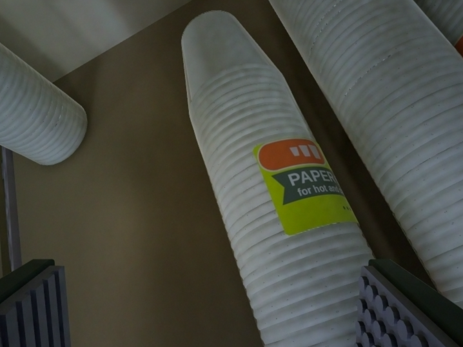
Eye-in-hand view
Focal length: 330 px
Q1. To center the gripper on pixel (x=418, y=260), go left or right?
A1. Relative to the gripper, pixel (x=418, y=260) is on the right.

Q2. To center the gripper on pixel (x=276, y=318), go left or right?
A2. Relative to the gripper, pixel (x=276, y=318) is on the right.

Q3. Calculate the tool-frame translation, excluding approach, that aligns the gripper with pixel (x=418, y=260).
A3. Aligning the claw with pixel (x=418, y=260) in the gripper's frame takes 3.4in to the right and 0.7in down.

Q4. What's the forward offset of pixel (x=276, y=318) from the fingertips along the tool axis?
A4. Counting only the direction the gripper points, pixel (x=276, y=318) is ahead of the jaw tips by 1.2in.

